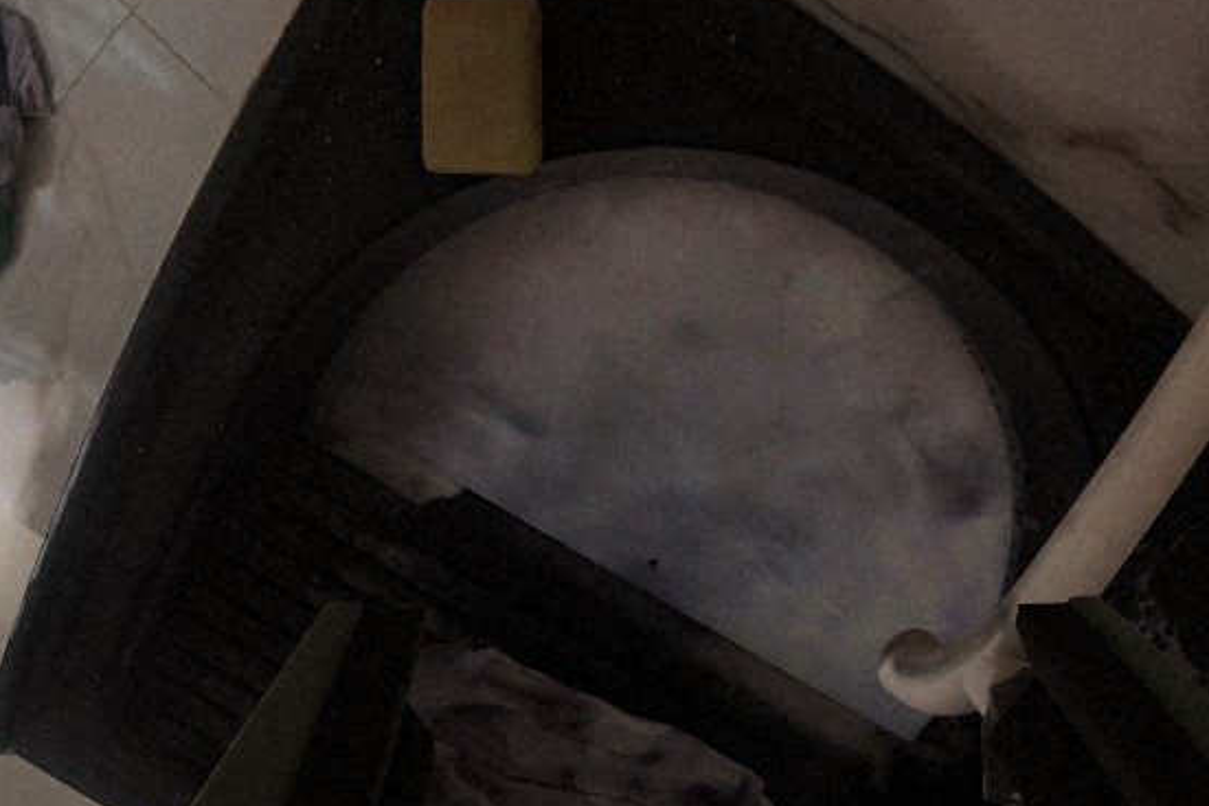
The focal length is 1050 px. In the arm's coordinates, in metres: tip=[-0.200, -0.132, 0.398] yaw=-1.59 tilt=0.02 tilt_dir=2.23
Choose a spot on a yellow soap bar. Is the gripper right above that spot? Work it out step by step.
Yellow soap bar: at (466, 97)
Going straight down, the gripper lands at: (627, 240)
Gap right in the image ≈ -0.067 m
Gap up in the image ≈ 0.073 m
Image right, in the arm's axes = (cos(yaw), sin(yaw)) = (cos(-1.59), sin(-1.59)) = (-0.019, -1.000)
Image up, in the arm's axes = (-sin(yaw), cos(yaw)) = (1.000, -0.019)
Move = gap right * image right + gap up * image up = -0.067 * (-0.019, -1.000) + 0.073 * (1.000, -0.019) = (0.074, 0.066) m
Target = tip + move = (-0.200, -0.132) + (0.074, 0.066) = (-0.126, -0.066) m
Length of the move = sqrt(0.074^2 + 0.066^2) = 0.099 m
Lined up (within 0.02 m)? 0.099 >= 0.02, so no
